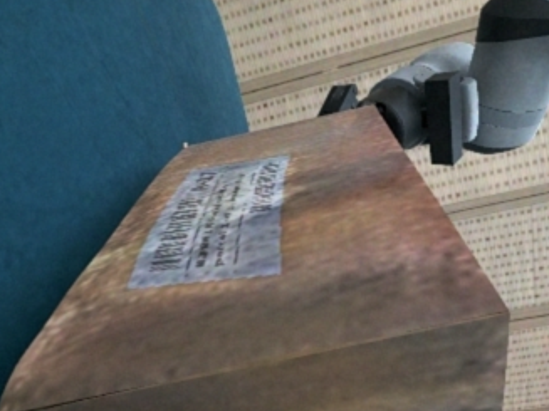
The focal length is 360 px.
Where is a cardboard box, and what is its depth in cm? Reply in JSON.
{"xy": [197, 331], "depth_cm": 11.6}
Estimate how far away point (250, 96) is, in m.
1.082
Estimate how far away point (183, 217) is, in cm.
18.2
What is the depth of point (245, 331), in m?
0.112
